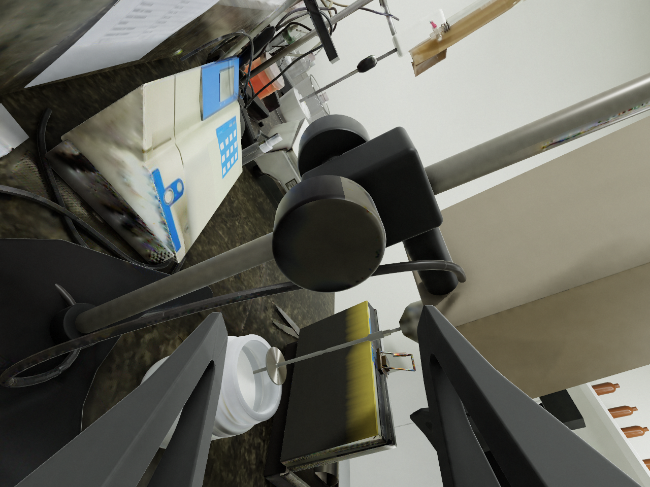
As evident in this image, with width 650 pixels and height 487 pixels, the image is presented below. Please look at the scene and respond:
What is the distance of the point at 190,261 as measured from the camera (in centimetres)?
44.0

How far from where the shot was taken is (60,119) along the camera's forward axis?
1.135ft

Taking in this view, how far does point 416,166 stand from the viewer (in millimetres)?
148

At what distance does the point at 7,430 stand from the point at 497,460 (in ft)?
0.837

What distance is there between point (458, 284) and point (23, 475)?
275mm

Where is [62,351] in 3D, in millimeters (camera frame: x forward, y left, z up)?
(162, 126, -52)

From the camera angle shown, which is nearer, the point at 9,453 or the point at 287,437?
the point at 9,453

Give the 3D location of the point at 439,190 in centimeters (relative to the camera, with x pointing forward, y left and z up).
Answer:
(16.7, -5.7, 2.6)

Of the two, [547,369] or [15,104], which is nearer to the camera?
[547,369]

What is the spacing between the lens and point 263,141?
62.6 centimetres

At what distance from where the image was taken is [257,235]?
63.9 cm

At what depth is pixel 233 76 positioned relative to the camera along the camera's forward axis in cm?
49.9

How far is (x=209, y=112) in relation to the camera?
435 mm

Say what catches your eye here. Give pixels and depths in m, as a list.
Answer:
- paper sheet (117,27): 0.294 m

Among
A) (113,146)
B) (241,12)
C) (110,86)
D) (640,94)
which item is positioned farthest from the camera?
(241,12)

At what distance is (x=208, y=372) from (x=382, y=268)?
98mm

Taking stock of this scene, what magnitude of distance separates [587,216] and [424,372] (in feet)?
0.518

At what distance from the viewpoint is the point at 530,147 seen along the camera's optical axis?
0.153m
